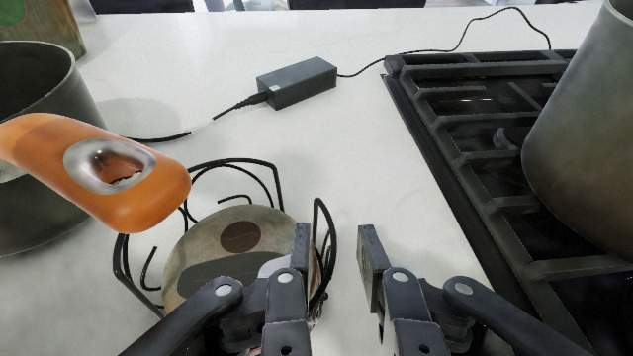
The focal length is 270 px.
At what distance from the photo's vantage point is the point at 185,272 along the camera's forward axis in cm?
18.0

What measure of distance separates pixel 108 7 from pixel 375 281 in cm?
111.4

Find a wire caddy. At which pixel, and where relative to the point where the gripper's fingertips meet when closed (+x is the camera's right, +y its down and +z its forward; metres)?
(328,271), offset (-0.003, 0.015, -0.003)

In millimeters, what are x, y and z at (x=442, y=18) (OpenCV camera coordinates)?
(291, -368, 633)

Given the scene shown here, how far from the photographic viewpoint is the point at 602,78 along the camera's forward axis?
0.165 metres

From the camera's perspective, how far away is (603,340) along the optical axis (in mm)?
205

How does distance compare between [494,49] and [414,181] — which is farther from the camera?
[494,49]

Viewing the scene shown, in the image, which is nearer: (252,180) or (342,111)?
(252,180)

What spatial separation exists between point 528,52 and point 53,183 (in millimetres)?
606

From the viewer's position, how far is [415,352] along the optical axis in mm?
63

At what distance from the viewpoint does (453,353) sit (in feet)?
0.298

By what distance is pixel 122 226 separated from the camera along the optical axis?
82 mm

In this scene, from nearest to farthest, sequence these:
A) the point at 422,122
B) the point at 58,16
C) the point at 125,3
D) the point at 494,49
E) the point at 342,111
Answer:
the point at 422,122 < the point at 342,111 < the point at 58,16 < the point at 494,49 < the point at 125,3

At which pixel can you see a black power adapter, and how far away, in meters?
(302, 78), 0.373 meters

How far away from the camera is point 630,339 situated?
20.0 cm

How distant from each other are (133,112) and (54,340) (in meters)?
0.280

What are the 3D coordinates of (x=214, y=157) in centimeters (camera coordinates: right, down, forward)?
(-11.6, -2.3, 31.1)

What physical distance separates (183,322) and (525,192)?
0.355 m

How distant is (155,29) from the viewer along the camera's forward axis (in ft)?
1.893

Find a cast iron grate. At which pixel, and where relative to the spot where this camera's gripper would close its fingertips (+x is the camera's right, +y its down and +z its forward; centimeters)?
(550, 304), offset (14.8, 5.4, 4.5)
